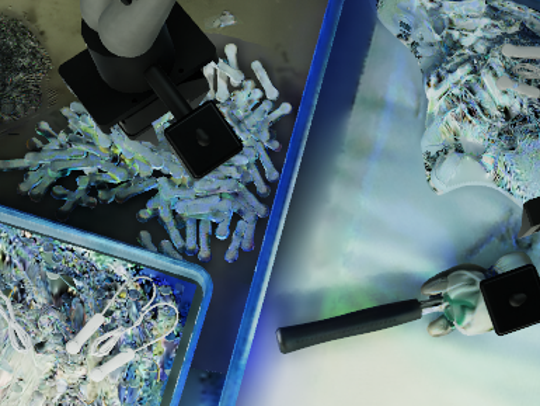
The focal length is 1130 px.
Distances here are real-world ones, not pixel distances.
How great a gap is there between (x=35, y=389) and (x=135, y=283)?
118 mm

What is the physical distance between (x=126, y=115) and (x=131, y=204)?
8.58 inches

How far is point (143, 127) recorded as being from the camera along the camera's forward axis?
0.840 metres

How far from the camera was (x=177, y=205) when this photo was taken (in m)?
1.019

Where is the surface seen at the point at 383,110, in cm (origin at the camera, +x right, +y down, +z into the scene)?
(10.6, -8.6, 105.1)

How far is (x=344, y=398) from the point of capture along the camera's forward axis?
3.296 feet

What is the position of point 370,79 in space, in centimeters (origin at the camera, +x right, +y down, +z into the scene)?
(9.5, -11.5, 105.4)

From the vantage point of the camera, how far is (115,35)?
0.766 metres

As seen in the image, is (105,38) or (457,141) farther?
(457,141)

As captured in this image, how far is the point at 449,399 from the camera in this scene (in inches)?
39.91

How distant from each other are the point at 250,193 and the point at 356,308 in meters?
0.143

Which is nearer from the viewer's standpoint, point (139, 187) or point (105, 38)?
point (105, 38)

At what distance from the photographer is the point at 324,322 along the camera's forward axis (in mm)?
990

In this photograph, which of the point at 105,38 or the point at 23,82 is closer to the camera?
the point at 105,38

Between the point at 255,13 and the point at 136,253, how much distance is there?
0.887 ft

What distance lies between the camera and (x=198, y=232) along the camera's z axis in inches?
40.49

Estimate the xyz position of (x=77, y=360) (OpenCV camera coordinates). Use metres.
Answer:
(-0.158, 0.130, 0.942)

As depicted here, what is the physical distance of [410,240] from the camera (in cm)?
103.4

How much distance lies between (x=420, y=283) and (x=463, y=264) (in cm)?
4.4

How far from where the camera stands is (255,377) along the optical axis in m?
0.999

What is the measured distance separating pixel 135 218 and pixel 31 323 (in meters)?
0.145
